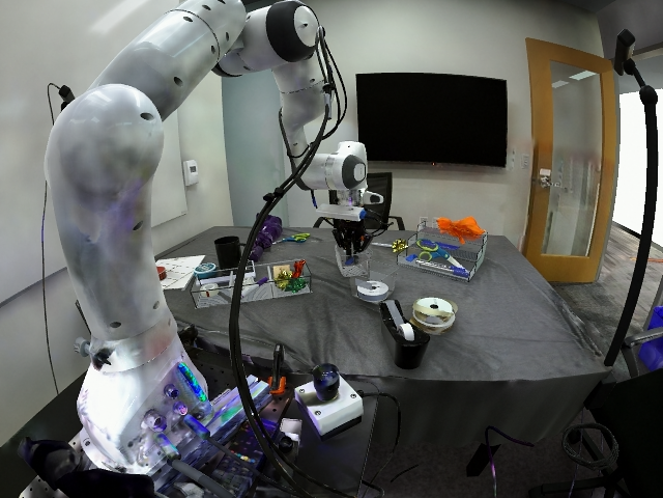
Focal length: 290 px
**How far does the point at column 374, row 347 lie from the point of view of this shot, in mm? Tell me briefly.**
That's 553 mm.

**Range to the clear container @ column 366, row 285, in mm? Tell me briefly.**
691 mm from the camera.

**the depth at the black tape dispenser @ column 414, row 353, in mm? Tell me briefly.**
About 455 mm from the camera.

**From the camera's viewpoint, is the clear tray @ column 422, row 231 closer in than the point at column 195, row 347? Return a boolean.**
False

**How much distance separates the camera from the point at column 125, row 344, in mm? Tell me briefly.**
It's 241 mm away.

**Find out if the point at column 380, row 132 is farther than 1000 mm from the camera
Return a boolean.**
True

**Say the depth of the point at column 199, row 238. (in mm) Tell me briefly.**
Around 1332 mm.

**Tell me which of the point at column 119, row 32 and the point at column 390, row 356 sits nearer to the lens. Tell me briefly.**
It's the point at column 390, row 356.

